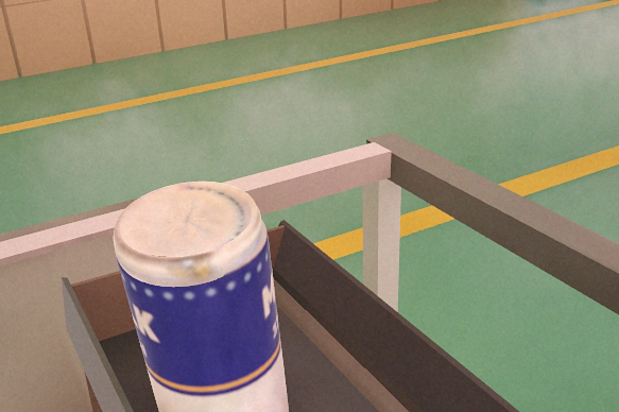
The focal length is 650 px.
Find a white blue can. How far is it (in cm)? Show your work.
Position in the image: (243, 389)
Edge pixels: (147, 372), (280, 337)
Span in the image = √((280 − 147)² + (372 − 337)²) = 138 px
Real span ≈ 6.3 cm
Distance = focal length × real span ÷ span in the image = 650 × 6.3 ÷ 138 = 29.7 cm
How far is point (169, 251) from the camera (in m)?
0.257
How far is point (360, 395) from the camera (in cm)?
35.6
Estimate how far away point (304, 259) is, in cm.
41.3
